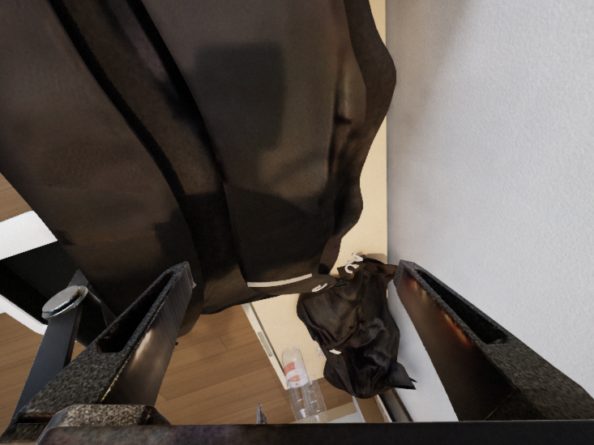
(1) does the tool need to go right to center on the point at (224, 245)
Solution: No.
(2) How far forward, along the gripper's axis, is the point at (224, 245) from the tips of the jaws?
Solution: Around 113mm.
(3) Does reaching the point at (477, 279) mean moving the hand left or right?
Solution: Right.
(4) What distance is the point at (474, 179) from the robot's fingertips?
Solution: Around 286mm.
